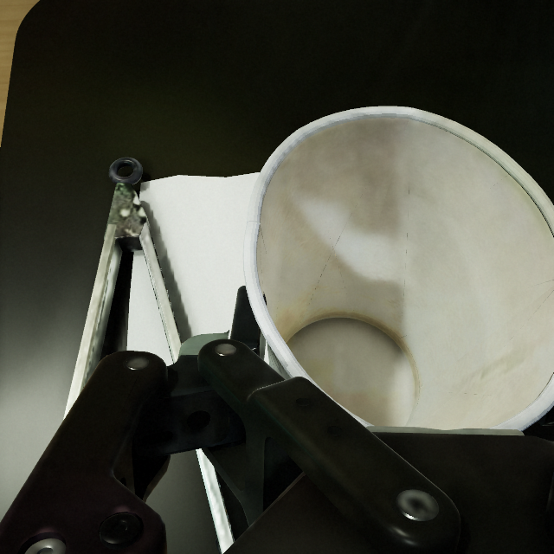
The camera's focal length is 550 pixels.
how far apart point (359,25) and point (363,290)
[1] 31 cm
[2] 62 cm
[3] 15 cm
[4] 7 cm
[1]
How far apart are point (360,246) and point (252,298) in real space, point to point?
[1] 9 cm
[2] 18 cm
[1]
How far away from the viewer does point (359,25) sit?
[1] 96 cm
[2] 45 cm
[2]
what depth is point (360,246) at
[1] 20 cm
[2] 13 cm
[3] 33 cm
[4] 8 cm
[1]
Of the two, point (252,298) and point (196,36), which is closest to the camera?
[1] point (196,36)
[2] point (252,298)
[2]
From where the camera stands, is point (388,518) or point (6,448) closer?
[1] point (6,448)
[2] point (388,518)
[2]
What's the depth to point (363,290)?
[1] 23 cm
[2] 43 cm
[3] 12 cm
[1]
